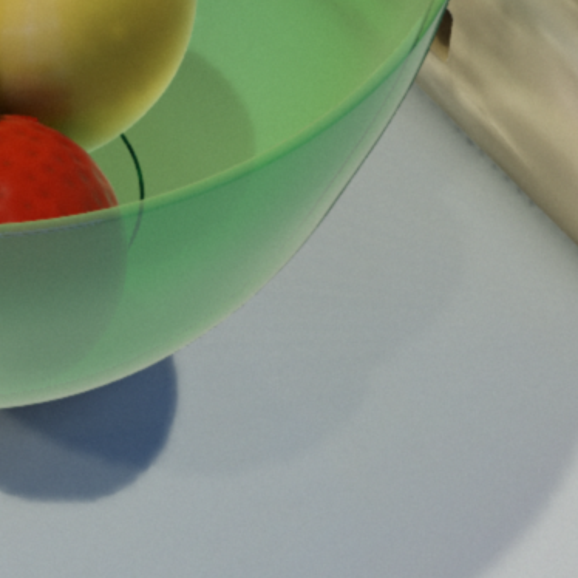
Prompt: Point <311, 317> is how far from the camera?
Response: The depth is 50.9 centimetres.

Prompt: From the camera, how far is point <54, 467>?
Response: The depth is 48.7 centimetres.

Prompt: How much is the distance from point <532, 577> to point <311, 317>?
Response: My estimate is 6.0 centimetres.

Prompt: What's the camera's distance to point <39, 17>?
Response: Close to 48.2 centimetres.

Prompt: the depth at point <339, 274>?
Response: Point <339, 274> sits about 51.6 centimetres away.

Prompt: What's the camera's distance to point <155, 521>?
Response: Looks like 48.2 centimetres.

